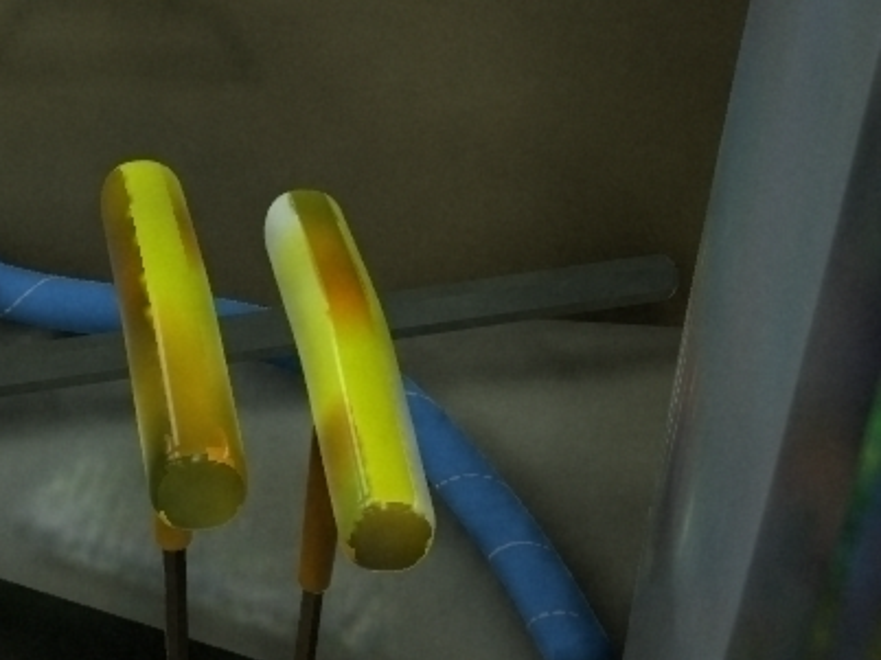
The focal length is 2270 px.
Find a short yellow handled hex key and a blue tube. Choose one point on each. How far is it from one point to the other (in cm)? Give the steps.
Short yellow handled hex key: pixel (172, 290), depth ≈ 29.8 cm
Blue tube: pixel (564, 628), depth ≈ 41.2 cm
Gap in the image plane ≈ 9.1 cm
Depth gap = 41.2 - 29.8 = 11.4 cm
Straight-line distance = √(gap in the image plane² + depth gap²) = √(9.1² + 11.4²) = 14.6 cm
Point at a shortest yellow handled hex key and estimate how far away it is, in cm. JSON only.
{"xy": [386, 522], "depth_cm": 27.9}
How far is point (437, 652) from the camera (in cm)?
42.4
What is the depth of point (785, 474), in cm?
23.3
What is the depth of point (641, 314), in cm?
52.3
